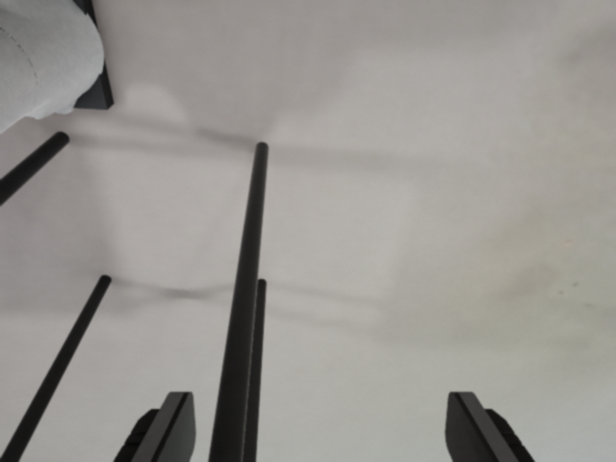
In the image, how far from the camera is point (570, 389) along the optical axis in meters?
1.11

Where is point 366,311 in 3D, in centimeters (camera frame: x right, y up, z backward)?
(13.0, -18.0, -88.3)

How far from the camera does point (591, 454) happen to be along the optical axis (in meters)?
1.37

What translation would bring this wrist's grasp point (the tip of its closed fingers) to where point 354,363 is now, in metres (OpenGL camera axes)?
(0.114, -0.274, -0.858)

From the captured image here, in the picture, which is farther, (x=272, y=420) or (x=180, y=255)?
(x=272, y=420)

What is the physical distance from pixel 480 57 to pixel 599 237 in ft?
1.55

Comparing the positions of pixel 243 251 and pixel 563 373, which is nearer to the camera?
pixel 243 251

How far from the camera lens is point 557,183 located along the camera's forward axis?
705 millimetres

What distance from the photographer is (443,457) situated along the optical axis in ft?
4.38

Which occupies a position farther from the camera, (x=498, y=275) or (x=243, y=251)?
(x=498, y=275)

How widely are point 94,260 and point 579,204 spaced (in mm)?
925

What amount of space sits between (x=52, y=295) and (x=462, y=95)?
86.2 centimetres

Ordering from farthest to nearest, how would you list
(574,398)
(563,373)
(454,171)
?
(574,398) > (563,373) > (454,171)

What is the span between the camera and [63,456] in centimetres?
121.7

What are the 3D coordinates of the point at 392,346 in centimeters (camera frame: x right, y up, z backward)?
(20.5, -28.0, -96.2)

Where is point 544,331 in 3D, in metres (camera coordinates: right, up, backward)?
(0.571, -0.243, -0.954)

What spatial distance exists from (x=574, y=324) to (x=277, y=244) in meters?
0.74

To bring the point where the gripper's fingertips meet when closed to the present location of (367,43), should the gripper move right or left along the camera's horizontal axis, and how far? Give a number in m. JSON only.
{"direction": "right", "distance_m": 0.079}

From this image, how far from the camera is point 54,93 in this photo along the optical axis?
18.13 inches

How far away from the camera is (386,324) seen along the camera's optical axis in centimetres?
91.4

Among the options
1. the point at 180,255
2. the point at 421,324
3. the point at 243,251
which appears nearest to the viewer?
the point at 243,251

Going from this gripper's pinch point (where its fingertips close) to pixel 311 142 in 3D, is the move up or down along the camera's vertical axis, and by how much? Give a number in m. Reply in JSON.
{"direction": "up", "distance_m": 0.203}

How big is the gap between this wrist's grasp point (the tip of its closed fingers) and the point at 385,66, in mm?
538

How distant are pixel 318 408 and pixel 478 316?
0.52m

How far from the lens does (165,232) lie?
731mm

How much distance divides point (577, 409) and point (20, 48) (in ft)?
5.01

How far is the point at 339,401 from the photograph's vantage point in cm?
110.0
